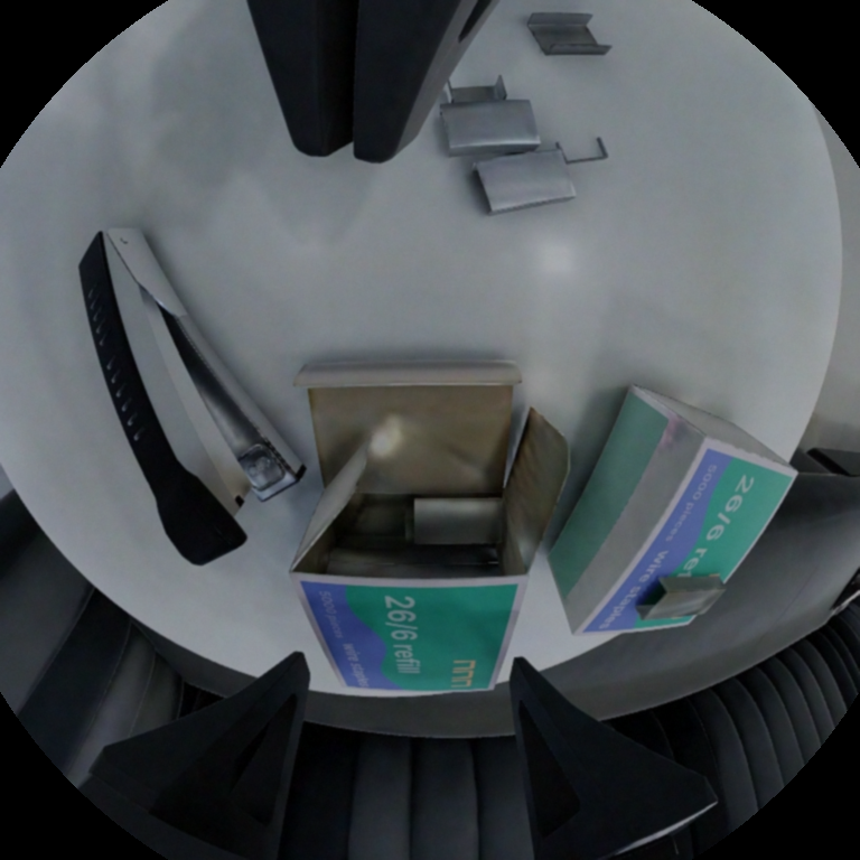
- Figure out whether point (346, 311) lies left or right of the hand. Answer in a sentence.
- Point (346, 311) is positioned to the gripper's left.
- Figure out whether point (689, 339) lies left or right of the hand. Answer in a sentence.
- Point (689, 339) is positioned to the gripper's right.
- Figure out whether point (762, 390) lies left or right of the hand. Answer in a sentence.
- Point (762, 390) is positioned to the gripper's right.
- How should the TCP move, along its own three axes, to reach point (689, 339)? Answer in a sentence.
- It's 0.082 m right, 0.107 m up and 0.005 m forward in the gripper's frame.
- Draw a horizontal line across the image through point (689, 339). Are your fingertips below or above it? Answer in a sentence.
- In the image, the fingertips are below point (689, 339).
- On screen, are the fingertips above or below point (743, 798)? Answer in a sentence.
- In the camera image, the fingertips are above point (743, 798).
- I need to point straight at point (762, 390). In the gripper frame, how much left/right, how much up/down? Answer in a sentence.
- To line the gripper up with point (762, 390) in its own frame, it should move 0.127 m right and 0.095 m up.
